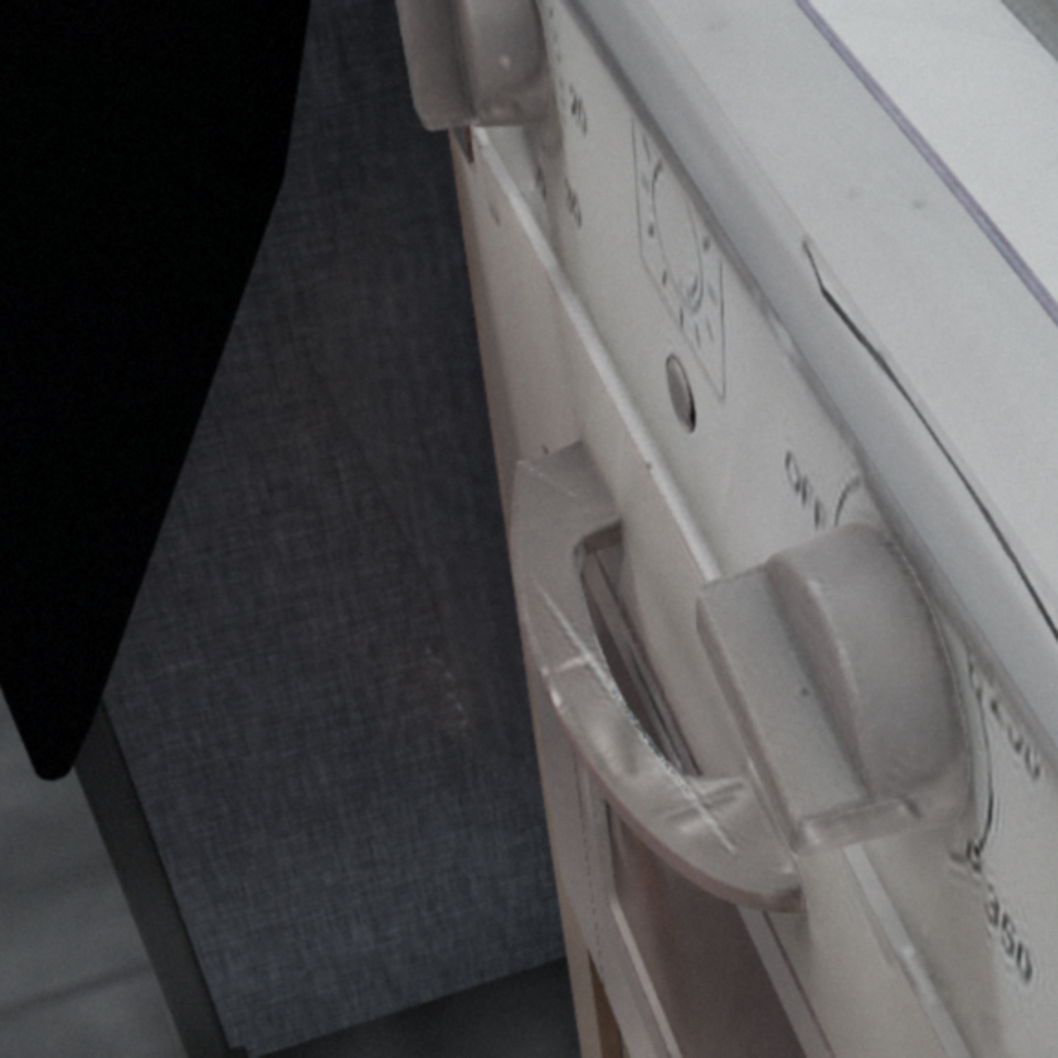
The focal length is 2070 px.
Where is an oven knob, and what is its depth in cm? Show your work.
Pixel: (838, 742)
Edges: (783, 549), (904, 833)
Size in the image = sqrt((904 - 783)^2 + (833 - 549)^2) = 309 px
True size ≈ 4.0 cm
Distance = focal length * true size / size in the image = 2070 * 4.0 / 309 = 26.8 cm
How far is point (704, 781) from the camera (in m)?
0.374
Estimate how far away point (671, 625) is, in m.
0.404
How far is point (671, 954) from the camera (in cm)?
53.3
